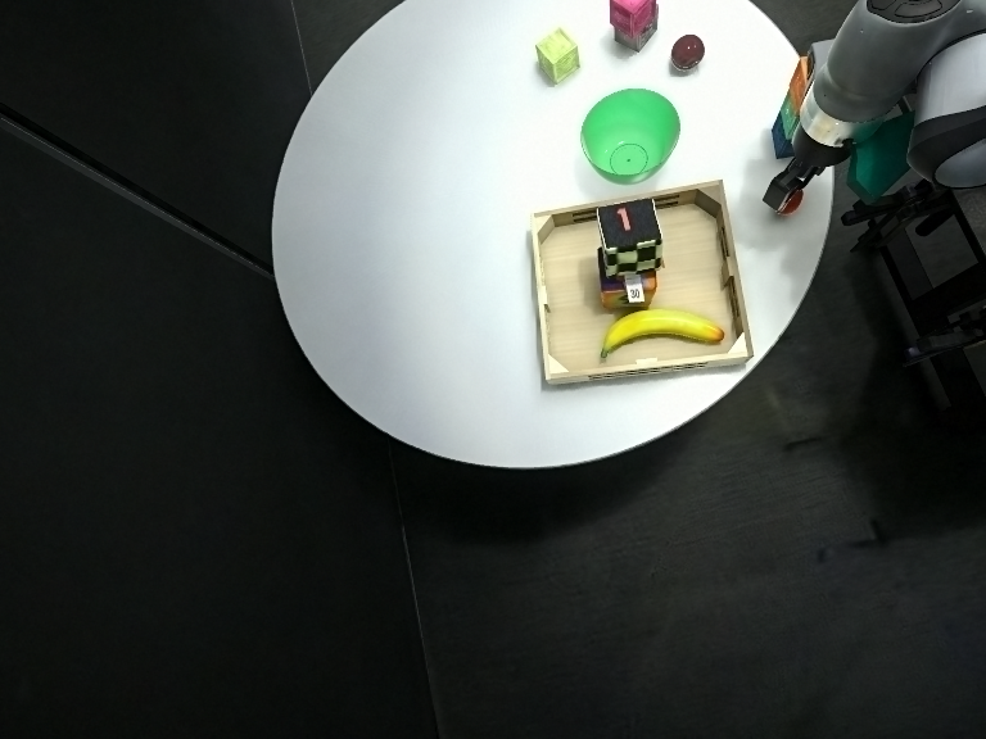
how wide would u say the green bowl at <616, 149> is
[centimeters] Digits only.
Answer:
15.5
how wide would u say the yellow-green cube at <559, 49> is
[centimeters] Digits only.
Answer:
7.8
